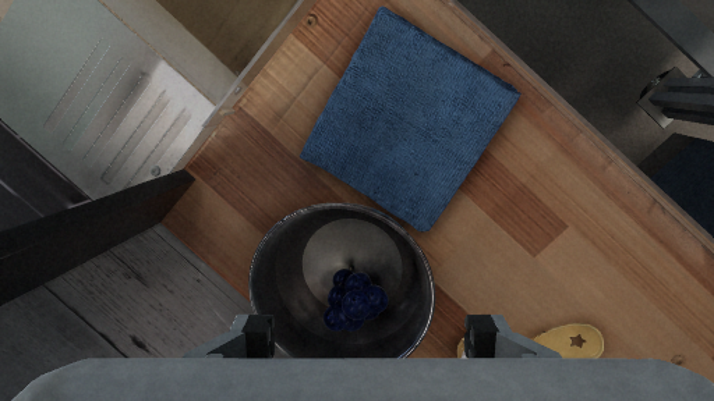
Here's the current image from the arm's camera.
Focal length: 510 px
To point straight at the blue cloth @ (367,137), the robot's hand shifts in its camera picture up.
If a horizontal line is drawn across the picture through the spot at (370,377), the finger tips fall above it.
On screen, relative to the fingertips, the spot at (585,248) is higher.
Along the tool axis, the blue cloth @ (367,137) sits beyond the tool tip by 5 inches.
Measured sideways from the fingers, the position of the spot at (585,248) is 6 inches to the right.
